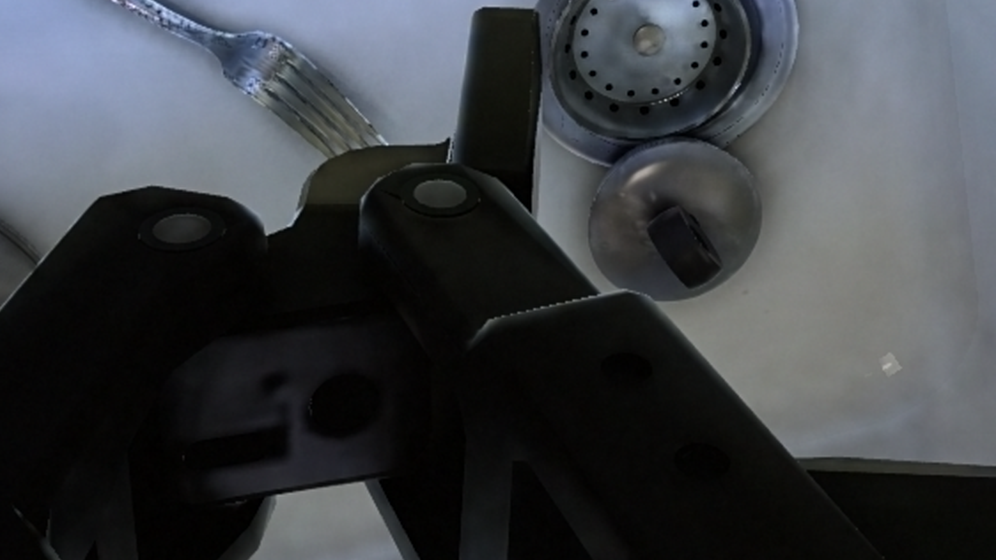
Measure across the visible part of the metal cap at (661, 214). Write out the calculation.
Physical size ≈ 7.4 cm
Endpoints: (597, 191), (754, 249)
Size in pixels = √((754 - 597)² + (249 - 191)²) = 167 px
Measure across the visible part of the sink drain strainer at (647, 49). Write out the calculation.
Physical size ≈ 8.3 cm
Endpoints: (549, 49), (749, 49)
Size in pixels = 749 - 549 = 200 px
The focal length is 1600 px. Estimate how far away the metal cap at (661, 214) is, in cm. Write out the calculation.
Depth = focal length · physical size / size in pixels = 1600 · 7.4 / 167 = 70.9 cm
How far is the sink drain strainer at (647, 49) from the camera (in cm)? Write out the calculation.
Depth = focal length · physical size / size in pixels = 1600 · 8.3 / 200 = 66.4 cm
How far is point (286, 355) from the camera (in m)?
0.11
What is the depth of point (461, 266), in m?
0.11
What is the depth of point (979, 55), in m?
0.62
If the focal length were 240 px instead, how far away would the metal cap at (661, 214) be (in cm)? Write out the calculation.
Depth = focal length · physical size / size in pixels = 240 · 7.4 / 167 = 10.6 cm
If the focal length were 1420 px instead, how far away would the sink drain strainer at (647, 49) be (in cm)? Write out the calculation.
Depth = focal length · physical size / size in pixels = 1420 · 8.3 / 200 = 58.9 cm
